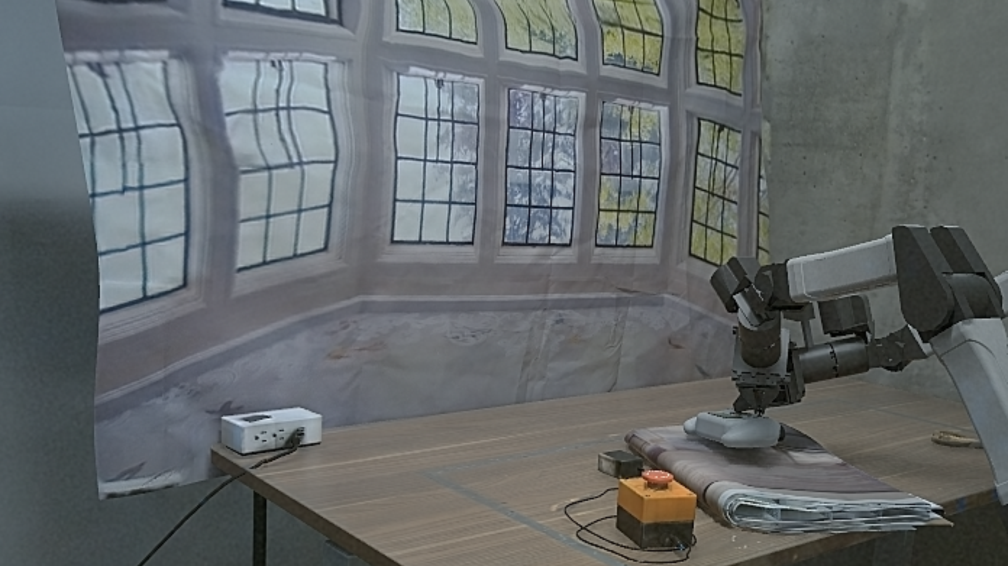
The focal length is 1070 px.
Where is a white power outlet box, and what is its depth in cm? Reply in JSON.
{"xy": [277, 426], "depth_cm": 161.7}
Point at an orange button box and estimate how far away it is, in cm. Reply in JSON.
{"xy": [652, 514], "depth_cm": 127.7}
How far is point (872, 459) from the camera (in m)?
1.732
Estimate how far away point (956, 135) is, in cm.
216.9
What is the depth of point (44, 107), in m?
2.095
